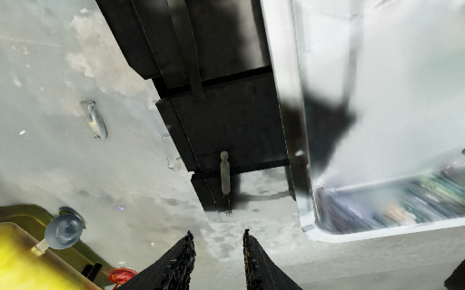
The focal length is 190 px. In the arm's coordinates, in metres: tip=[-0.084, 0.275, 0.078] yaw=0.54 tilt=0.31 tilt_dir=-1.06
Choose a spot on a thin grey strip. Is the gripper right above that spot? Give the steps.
Thin grey strip: at (189, 56)
Where the gripper would land: (225, 163)
Offset right in the image: about -0.022 m
Offset up in the image: about 0.088 m
Image right, in the arm's axes = (cos(yaw), sin(yaw)) = (cos(0.54), sin(0.54)) = (0.858, 0.514)
Image up, in the arm's axes = (-sin(yaw), cos(yaw)) = (-0.514, 0.858)
Move = offset right * image right + offset up * image up = -0.022 * (0.858, 0.514) + 0.088 * (-0.514, 0.858) = (-0.064, 0.064) m
New position = tip + move = (-0.084, 0.275) + (-0.064, 0.064) = (-0.148, 0.339) m
Length of the move = sqrt((-0.064)^2 + 0.064^2) = 0.091 m
Lined up (within 0.02 m)? 0.091 >= 0.02, so no
